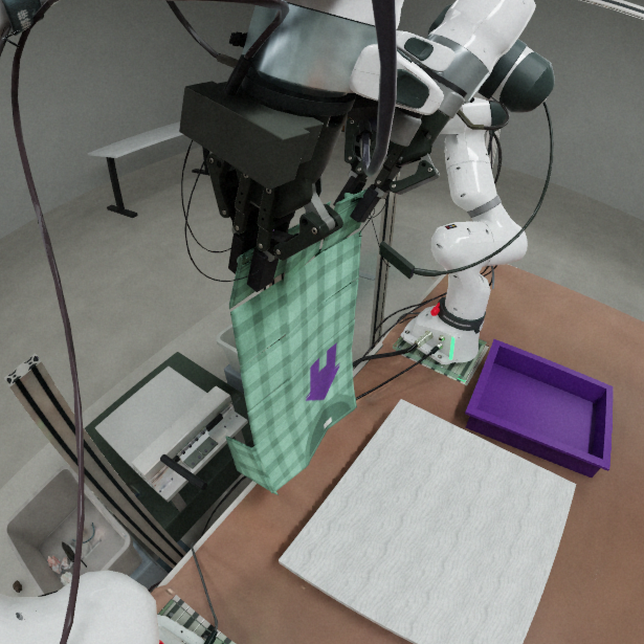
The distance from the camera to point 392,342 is 115.5 cm.
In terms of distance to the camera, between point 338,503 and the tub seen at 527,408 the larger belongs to the tub seen at 527,408.
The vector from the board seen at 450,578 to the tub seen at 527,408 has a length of 54.9 cm.
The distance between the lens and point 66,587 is 27.6 cm.
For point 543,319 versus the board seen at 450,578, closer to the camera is the board seen at 450,578.
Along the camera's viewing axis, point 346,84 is 21.0 cm out.
